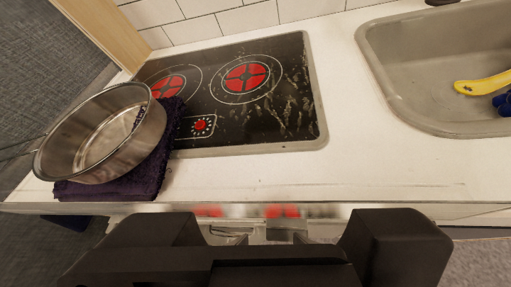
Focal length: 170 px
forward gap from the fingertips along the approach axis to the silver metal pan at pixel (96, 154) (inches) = 1.5
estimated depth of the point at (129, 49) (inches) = 10.8
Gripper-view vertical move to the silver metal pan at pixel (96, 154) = up
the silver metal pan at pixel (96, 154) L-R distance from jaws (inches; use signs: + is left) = +6.5
